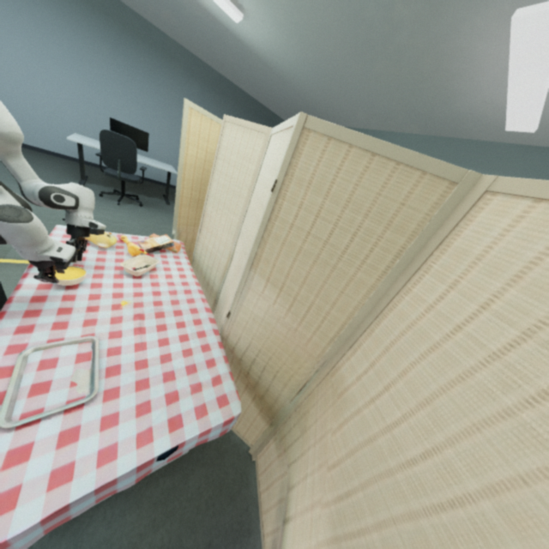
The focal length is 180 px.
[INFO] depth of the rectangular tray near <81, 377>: 59.1cm.
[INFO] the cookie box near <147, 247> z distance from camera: 121.9cm.
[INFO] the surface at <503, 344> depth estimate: 34.9cm.
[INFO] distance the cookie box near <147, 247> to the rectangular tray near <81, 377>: 84.2cm.
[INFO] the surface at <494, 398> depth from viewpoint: 34.4cm.
